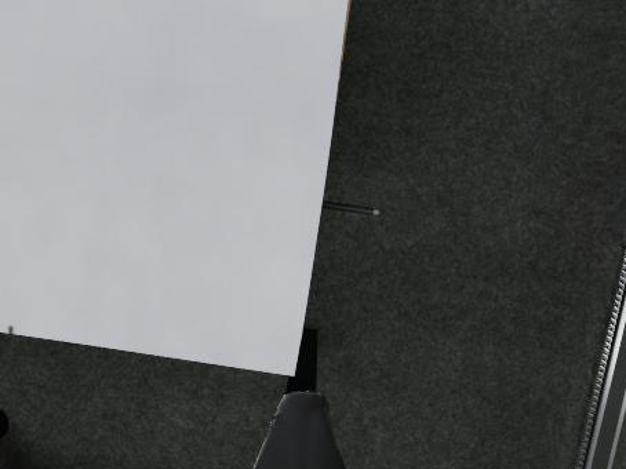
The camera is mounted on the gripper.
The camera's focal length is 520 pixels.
**Estimate the real-world distance between the surface at (213, 446) and the surface at (171, 408).
[A] 74.5 centimetres
[B] 11.8 centimetres
[C] 40.3 centimetres
[D] 21.8 centimetres**
B

**Estimate the real-world distance between the surface at (389, 426) and the surface at (625, 8).
[A] 95.7 centimetres
[B] 50.0 centimetres**
A

**Estimate the real-world distance between the surface at (401, 302) and the surface at (218, 320).
[A] 42.4 centimetres
[B] 72.5 centimetres**
B

**What is the depth value of the surface at (171, 408)?
[A] 109.9 centimetres
[B] 226.5 centimetres**
A

